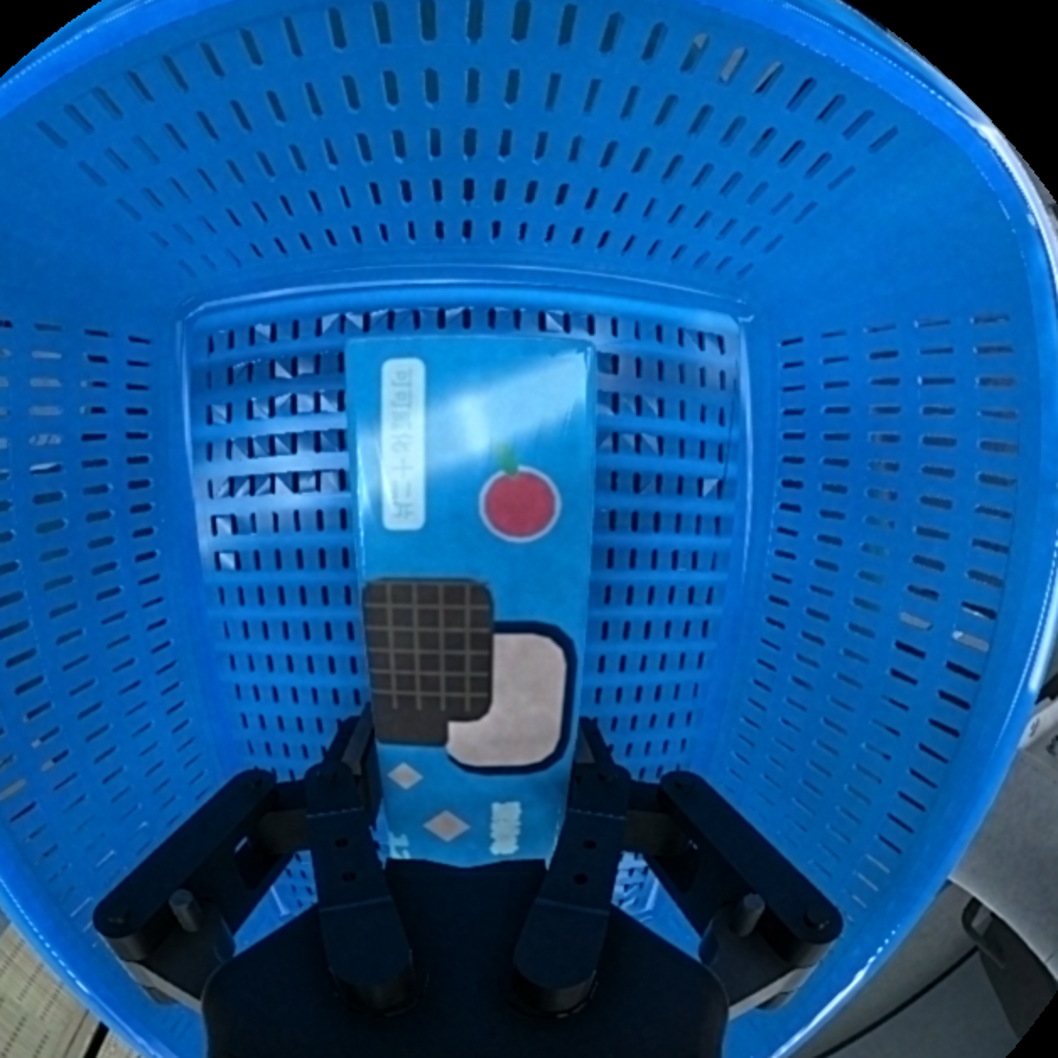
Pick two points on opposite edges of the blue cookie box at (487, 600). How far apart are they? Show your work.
Actual size ≈ 4.9 cm
Edges: (359, 600), (587, 600)
Apparent size = 587 − 359 = 228 px
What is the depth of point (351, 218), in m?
0.096
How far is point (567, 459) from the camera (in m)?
0.093
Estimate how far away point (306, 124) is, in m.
0.060
